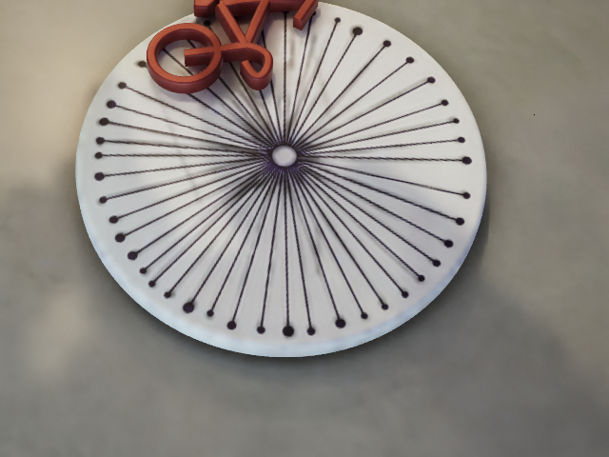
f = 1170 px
Estimate the camera's range to point (148, 443).
Options: 266 mm | 77 mm | 143 mm | 495 mm
266 mm
Could you estimate how far the red bicycle shaped keychain near (206, 78) is from the camera?
Options: 300 mm | 140 mm
300 mm
Let me check the distance from the white round coaster near (223, 243) to the red bicycle shaped keychain near (206, 78).
Options: 46 mm | 5 mm | 23 mm | 11 mm
46 mm
